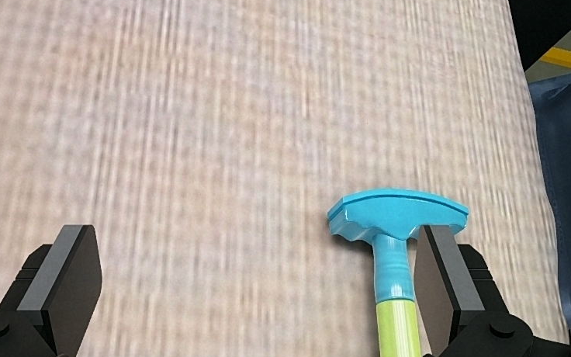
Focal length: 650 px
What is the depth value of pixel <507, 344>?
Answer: Approximately 12.7 cm
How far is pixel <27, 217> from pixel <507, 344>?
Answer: Approximately 23.1 cm
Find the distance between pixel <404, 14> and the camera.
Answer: Approximately 42.2 cm
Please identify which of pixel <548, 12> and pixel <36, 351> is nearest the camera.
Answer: Pixel <36, 351>
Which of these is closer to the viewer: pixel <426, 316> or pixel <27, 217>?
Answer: Pixel <426, 316>
